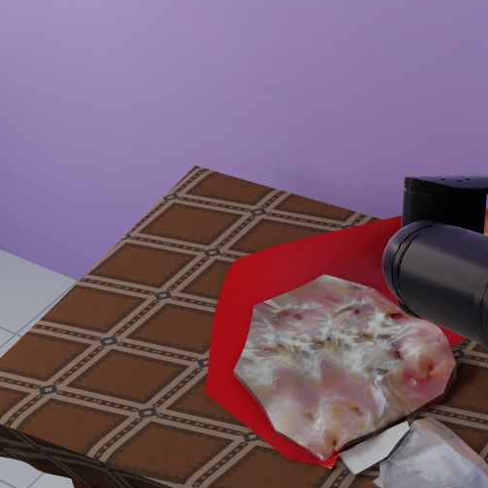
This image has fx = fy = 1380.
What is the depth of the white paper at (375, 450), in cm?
178.6
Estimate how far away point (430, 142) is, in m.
2.076
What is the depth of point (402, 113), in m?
2.072
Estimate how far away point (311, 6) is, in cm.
204.0
